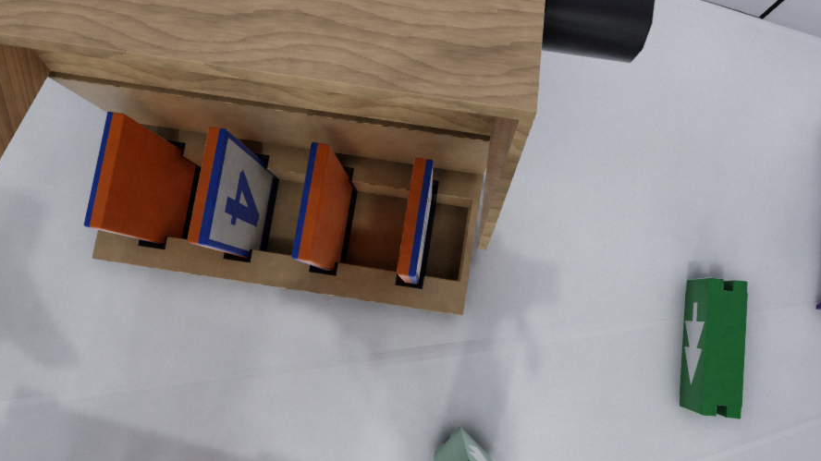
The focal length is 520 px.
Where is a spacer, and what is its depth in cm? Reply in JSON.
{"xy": [717, 381], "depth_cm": 26.2}
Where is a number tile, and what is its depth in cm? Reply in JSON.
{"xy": [410, 242], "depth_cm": 21.4}
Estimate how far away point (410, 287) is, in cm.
26.0
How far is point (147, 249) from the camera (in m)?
0.263
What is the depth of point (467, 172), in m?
0.265
